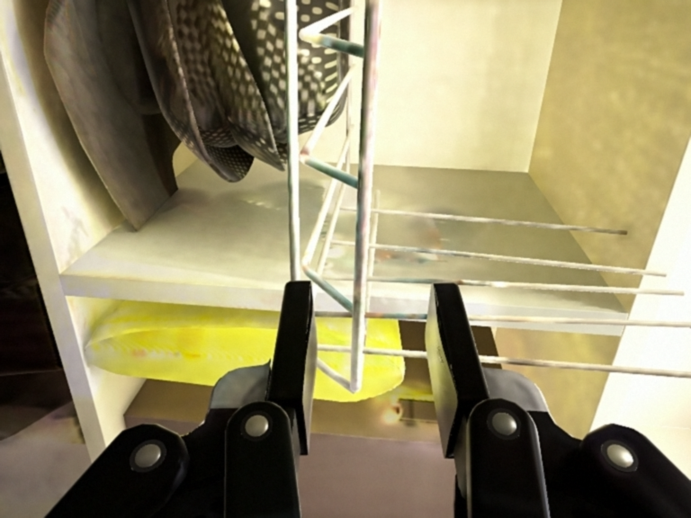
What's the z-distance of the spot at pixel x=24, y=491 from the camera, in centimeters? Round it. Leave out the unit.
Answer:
65
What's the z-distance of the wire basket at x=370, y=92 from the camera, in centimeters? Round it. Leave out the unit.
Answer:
15
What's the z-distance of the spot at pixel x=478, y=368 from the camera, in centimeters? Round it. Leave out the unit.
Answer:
11
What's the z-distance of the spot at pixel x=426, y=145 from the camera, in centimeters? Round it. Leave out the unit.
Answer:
61
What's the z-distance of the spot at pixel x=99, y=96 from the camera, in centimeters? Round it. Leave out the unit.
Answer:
37
